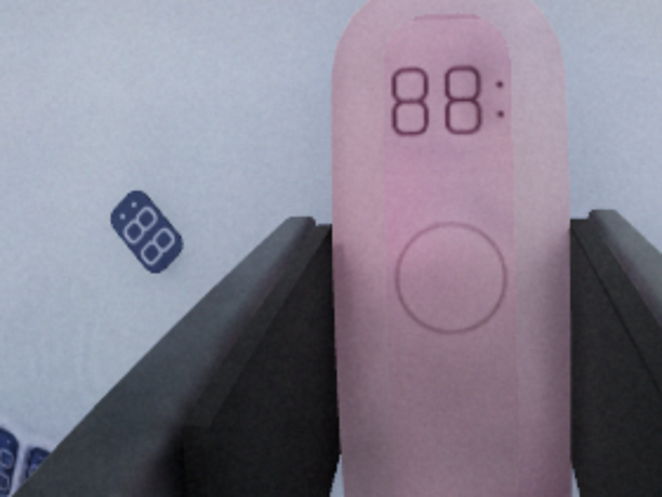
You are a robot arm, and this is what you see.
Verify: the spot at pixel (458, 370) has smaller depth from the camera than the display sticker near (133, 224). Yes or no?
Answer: Yes.
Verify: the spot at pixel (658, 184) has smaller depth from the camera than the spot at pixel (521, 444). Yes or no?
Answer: No.
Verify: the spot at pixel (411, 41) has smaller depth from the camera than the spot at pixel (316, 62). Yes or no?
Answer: Yes.
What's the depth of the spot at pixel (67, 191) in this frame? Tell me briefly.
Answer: 6.2 inches from the camera.
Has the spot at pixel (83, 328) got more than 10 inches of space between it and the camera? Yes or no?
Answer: No.
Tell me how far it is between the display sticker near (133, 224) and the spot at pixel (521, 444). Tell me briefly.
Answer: 4.0 inches or so.
